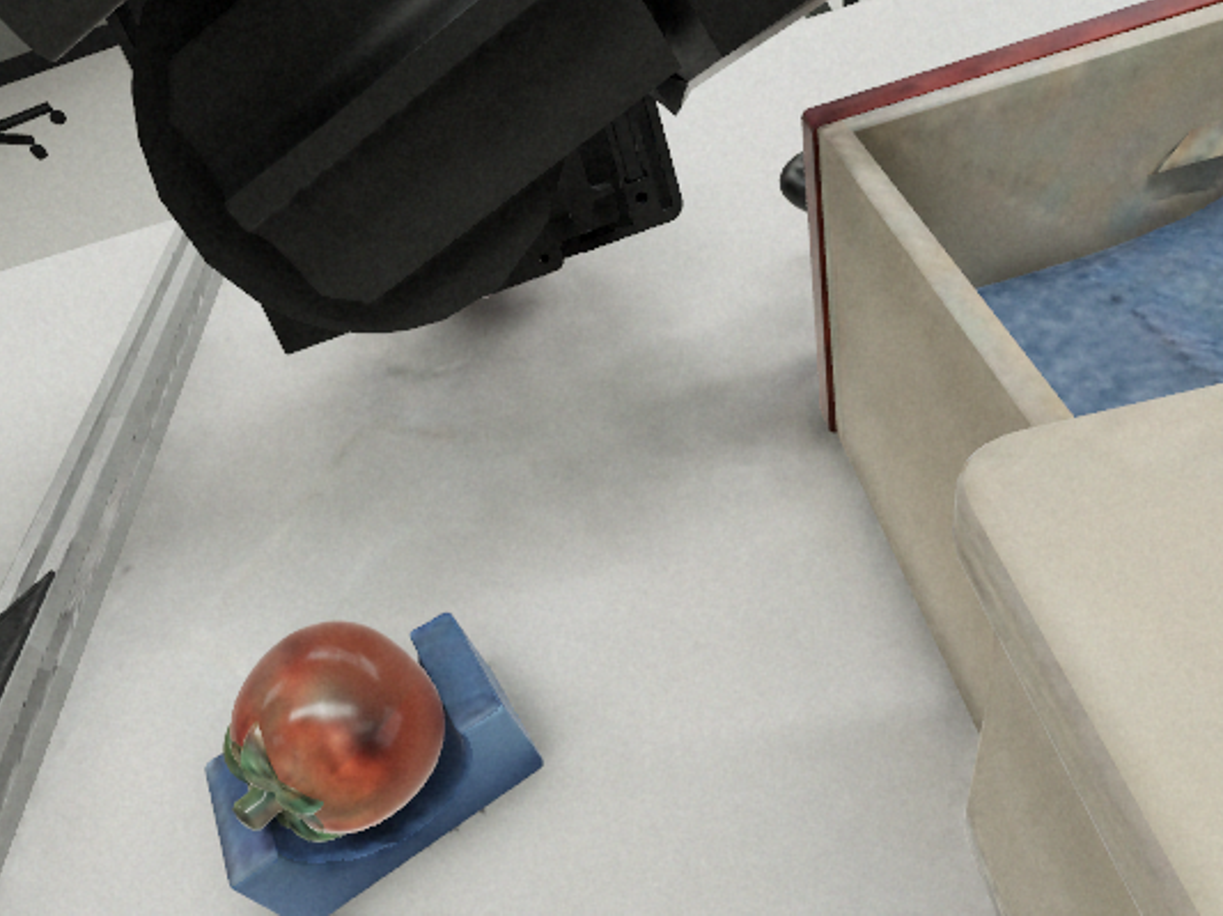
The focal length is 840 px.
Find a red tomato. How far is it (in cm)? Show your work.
Pixel: (361, 712)
Endpoints: (314, 842), (355, 622)
Span in the image = √((355 − 314)² + (842 − 622)²) = 224 px
Real span ≈ 4.1 cm
Depth = focal length × real span ÷ span in the image = 840 × 4.1 ÷ 224 = 15.4 cm
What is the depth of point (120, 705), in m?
0.234
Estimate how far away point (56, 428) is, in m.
0.347
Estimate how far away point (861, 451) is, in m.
0.202
